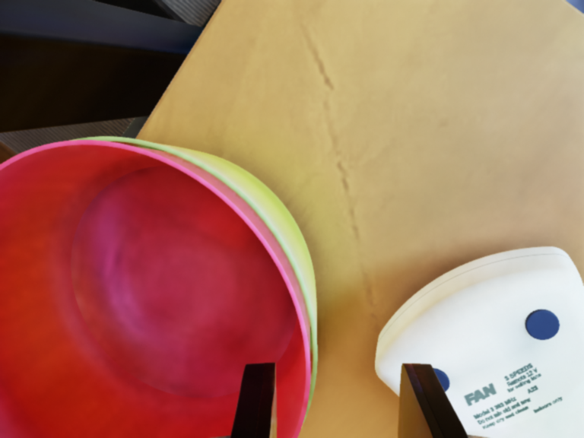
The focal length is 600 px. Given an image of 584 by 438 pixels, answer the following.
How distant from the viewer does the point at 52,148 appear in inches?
6.52

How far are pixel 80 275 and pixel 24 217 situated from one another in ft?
0.113

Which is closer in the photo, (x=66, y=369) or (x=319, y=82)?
(x=319, y=82)

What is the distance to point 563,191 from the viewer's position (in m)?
0.187

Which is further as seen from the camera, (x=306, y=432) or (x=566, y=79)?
(x=306, y=432)

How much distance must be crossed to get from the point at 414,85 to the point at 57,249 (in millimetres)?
139

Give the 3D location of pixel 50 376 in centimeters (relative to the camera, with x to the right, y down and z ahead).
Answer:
(-8.7, 5.6, 21.4)

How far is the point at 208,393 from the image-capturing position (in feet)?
0.728

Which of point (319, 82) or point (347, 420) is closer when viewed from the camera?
point (319, 82)

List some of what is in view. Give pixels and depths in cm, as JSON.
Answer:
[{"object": "green bowl", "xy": [303, 266], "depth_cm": 17.4}]

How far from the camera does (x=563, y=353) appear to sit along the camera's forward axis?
16.0 cm

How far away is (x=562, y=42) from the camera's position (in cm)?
17.8

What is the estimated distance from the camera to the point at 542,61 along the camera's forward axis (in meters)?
0.180

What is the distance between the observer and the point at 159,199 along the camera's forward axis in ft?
0.680

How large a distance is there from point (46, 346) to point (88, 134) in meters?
0.919

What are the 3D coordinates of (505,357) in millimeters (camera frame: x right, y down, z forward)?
(58, 37, 162)

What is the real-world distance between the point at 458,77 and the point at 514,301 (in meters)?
0.073

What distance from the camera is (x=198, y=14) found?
0.975 meters
